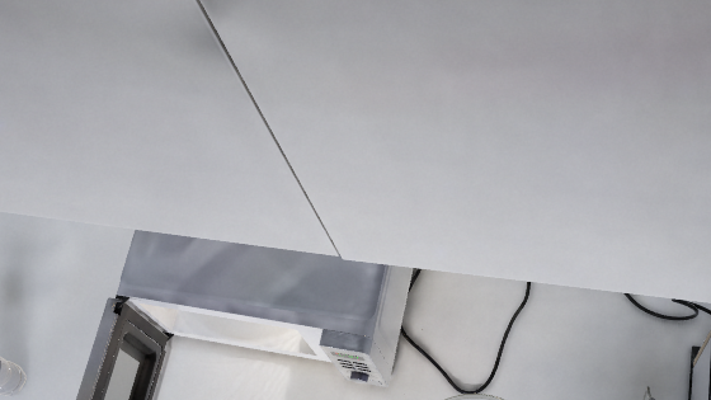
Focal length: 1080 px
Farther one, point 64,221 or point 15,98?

point 64,221

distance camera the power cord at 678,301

5.8 feet

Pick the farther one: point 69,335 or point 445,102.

point 69,335

